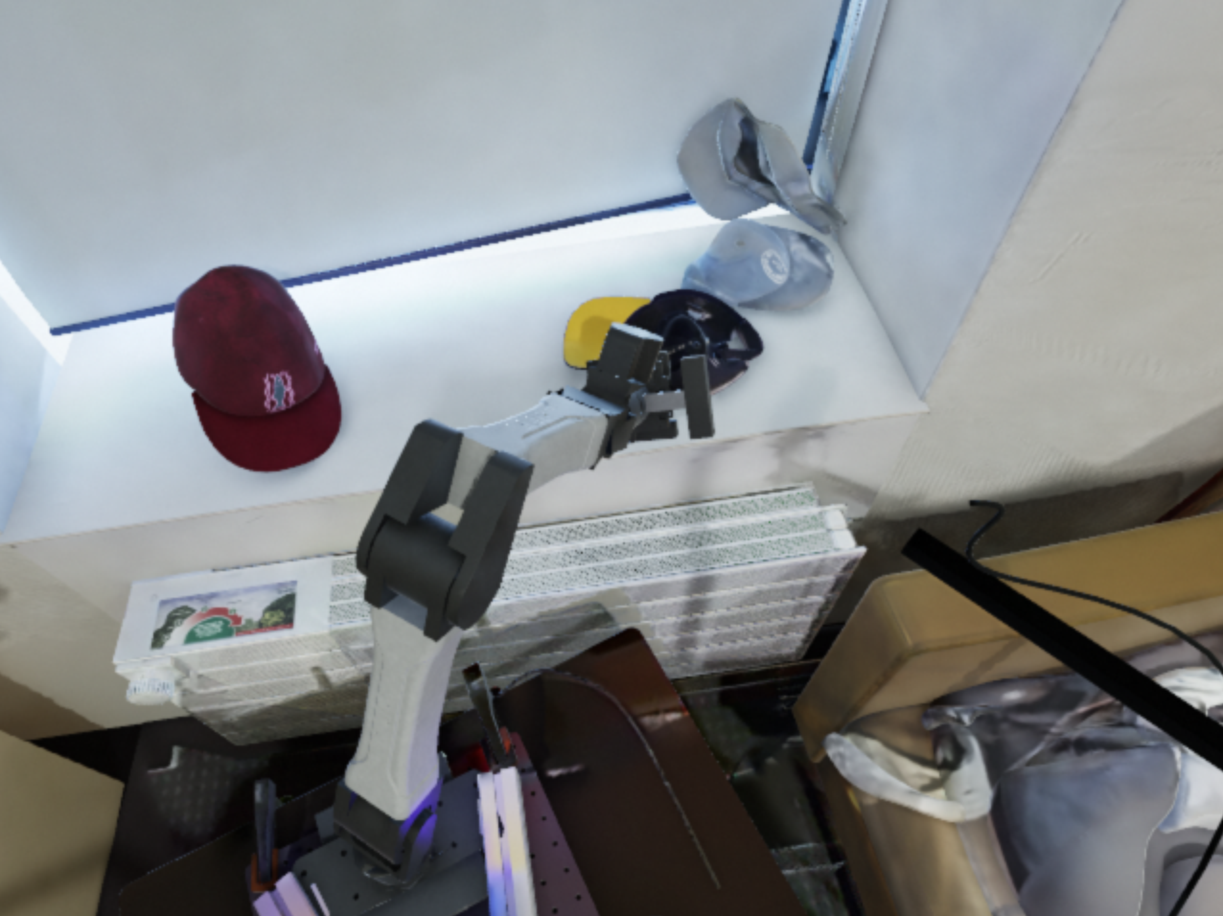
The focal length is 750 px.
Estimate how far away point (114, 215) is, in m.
1.020
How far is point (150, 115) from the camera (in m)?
0.930
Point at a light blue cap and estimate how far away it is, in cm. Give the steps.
Pixel: (796, 265)
Edge pixels: (703, 253), (829, 285)
Apparent size = √((829 − 703)² + (285 − 253)²) = 130 px
Actual size ≈ 19.8 cm
Distance = focal length × actual size ÷ apparent size = 750 × 19.8 ÷ 130 = 114.2 cm
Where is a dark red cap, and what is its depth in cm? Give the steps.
Pixel: (246, 401)
Edge pixels: (207, 272), (297, 465)
Apparent size = √((297 − 207)² + (465 − 272)²) = 213 px
Actual size ≈ 27.1 cm
Distance = focal length × actual size ÷ apparent size = 750 × 27.1 ÷ 213 = 95.4 cm
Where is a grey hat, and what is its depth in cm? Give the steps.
Pixel: (714, 160)
Edge pixels: (713, 217), (800, 155)
Apparent size = √((800 − 713)² + (217 − 155)²) = 107 px
Actual size ≈ 16.7 cm
Distance = focal length × actual size ÷ apparent size = 750 × 16.7 ÷ 107 = 117.1 cm
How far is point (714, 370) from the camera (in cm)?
103.2
